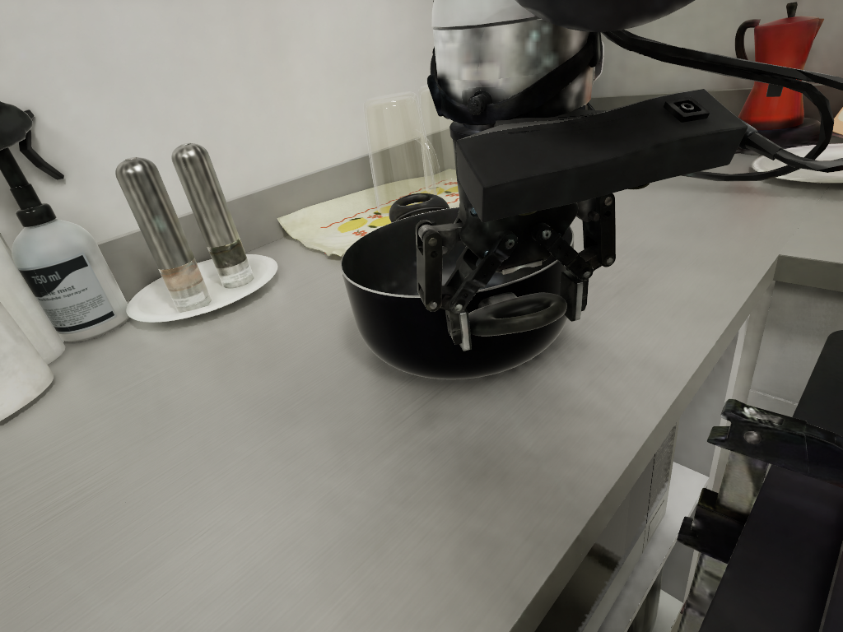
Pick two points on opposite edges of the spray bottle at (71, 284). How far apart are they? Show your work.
Actual span ≈ 16.3 cm
Opposite edges: (40, 224), (98, 335)
Apparent span = sqrt((98 - 40)^2 + (335 - 224)^2) = 125 px
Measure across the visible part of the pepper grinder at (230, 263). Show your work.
Actual span ≈ 4.9 cm
Opposite edges: (216, 269), (247, 258)
Apparent span = sqrt((247 - 216)^2 + (269 - 258)^2) = 33 px
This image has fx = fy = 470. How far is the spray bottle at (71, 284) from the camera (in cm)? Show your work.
Distance = focal length * actual span / apparent span = 470 * 16.3 / 125 = 61.3 cm
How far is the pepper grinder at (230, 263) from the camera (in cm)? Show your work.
Distance = focal length * actual span / apparent span = 470 * 4.9 / 33 = 69.8 cm
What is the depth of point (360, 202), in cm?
104.3
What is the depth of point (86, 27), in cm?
67.7
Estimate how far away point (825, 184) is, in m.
0.763
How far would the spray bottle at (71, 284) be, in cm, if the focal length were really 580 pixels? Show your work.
Distance = focal length * actual span / apparent span = 580 * 16.3 / 125 = 75.6 cm
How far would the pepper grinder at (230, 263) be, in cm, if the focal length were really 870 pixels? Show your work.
Distance = focal length * actual span / apparent span = 870 * 4.9 / 33 = 129.2 cm
